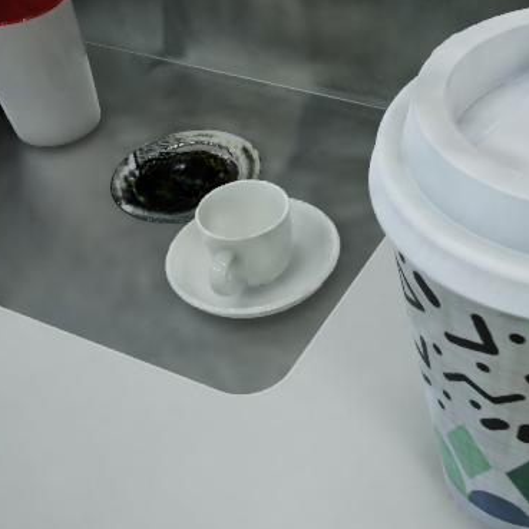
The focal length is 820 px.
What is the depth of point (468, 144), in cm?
15.2
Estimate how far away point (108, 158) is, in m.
0.682
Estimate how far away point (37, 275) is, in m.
0.590
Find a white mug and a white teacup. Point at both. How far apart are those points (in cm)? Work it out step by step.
White mug: pixel (29, 45), depth ~ 62.1 cm
White teacup: pixel (237, 225), depth ~ 57.3 cm
Difference in the image plane ~ 22.0 cm
Depth difference = 62.1 - 57.3 = 4.8 cm
Straight-line distance = sqrt(difference in the image plane**2 + depth difference**2) = sqrt(22.0**2 + 4.8**2) = 22.5 cm
